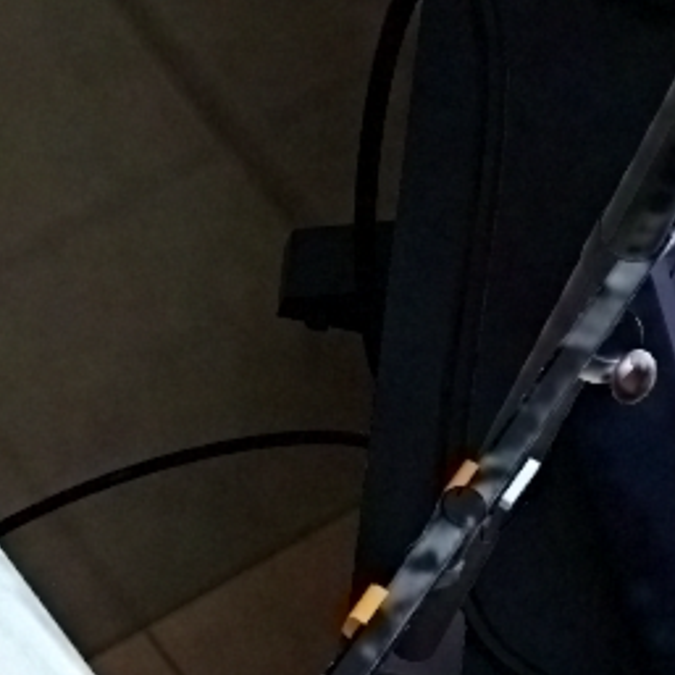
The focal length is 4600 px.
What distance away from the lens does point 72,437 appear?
12.567 feet

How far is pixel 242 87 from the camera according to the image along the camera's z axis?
404.5cm

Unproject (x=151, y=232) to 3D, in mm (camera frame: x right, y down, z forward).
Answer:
(-160, -90, 3949)

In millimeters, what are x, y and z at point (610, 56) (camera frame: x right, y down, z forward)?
(192, -197, 3234)

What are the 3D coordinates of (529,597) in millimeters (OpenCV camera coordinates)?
(125, 170, 3005)

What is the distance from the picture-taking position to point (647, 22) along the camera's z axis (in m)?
3.256

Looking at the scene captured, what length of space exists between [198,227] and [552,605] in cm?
102.6

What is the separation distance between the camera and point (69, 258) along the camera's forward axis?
391.8cm

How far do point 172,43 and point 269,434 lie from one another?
0.434 meters

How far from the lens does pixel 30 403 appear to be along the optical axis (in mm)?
3839

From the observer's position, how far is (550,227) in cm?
315.2

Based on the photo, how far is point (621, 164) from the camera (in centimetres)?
319.1

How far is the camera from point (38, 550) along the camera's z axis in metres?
3.770

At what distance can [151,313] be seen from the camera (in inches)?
153.84
